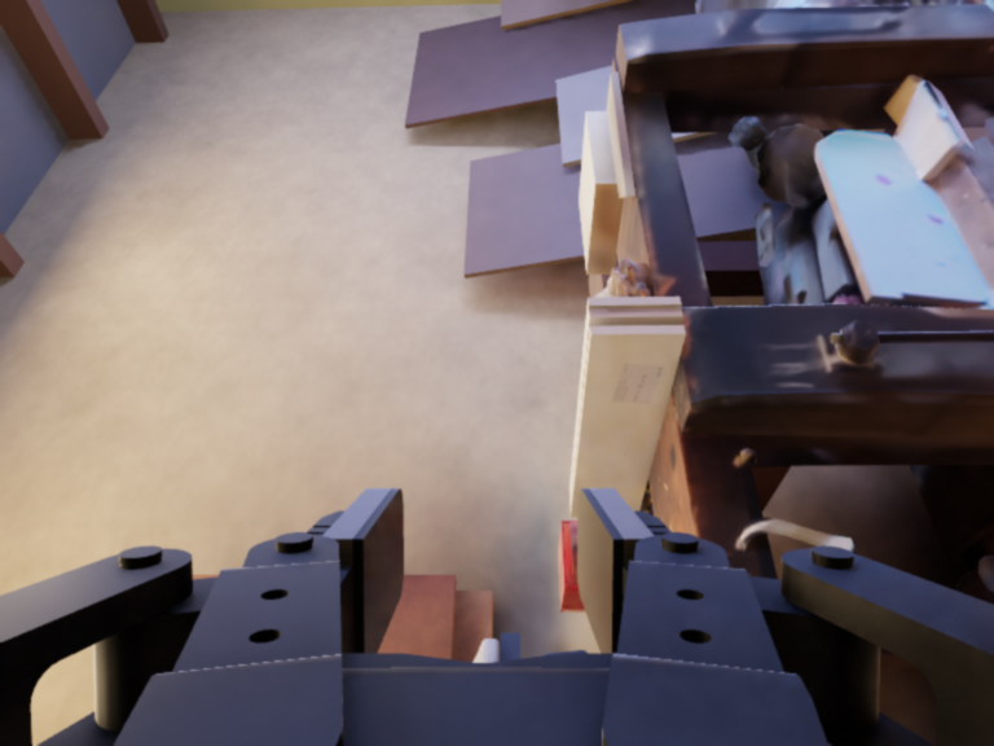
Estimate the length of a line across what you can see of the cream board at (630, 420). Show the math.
True size ≈ 11.7 cm
Edge pixels: (580, 415), (662, 424)
Size in the image = √((662 - 580)² + (424 - 415)²) = 82 px
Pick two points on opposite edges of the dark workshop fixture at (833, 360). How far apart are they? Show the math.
True size ≈ 16.7 cm
Edge pixels: (833, 304), (833, 436)
Size in the image = 436 - 304 = 132 px
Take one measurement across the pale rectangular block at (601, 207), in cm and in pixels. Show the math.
True size ≈ 33.0 cm
Edge pixels: (601, 111), (601, 274)
Size in the image = 274 - 111 = 163 px
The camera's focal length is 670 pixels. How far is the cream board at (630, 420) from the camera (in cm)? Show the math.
Depth = focal length · true size / size in the image = 670 · 11.7 / 82 = 95.6 cm
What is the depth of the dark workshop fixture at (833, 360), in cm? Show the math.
Depth = focal length · true size / size in the image = 670 · 16.7 / 132 = 84.8 cm
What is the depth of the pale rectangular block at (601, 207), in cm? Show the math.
Depth = focal length · true size / size in the image = 670 · 33.0 / 163 = 135.6 cm
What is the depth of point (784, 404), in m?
0.783
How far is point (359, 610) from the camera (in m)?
0.101
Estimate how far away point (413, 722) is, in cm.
5.3
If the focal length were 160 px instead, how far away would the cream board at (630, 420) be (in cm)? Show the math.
Depth = focal length · true size / size in the image = 160 · 11.7 / 82 = 22.8 cm
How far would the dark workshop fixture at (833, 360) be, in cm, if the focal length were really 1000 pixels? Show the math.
Depth = focal length · true size / size in the image = 1000 · 16.7 / 132 = 126.5 cm
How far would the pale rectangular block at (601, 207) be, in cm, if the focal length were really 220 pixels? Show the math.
Depth = focal length · true size / size in the image = 220 · 33.0 / 163 = 44.5 cm
